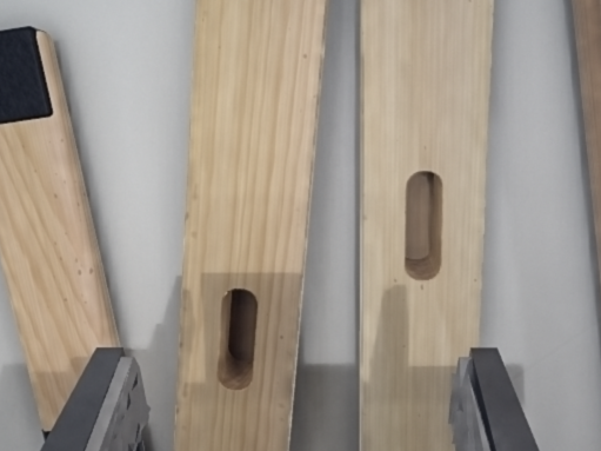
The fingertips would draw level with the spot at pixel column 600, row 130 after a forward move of nine centimetres.
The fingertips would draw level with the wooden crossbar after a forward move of eight centimetres.
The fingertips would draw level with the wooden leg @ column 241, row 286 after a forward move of seven centimetres.
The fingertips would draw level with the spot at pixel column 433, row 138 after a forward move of nine centimetres.
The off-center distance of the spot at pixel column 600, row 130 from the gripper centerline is eight centimetres right.
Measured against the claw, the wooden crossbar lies left.
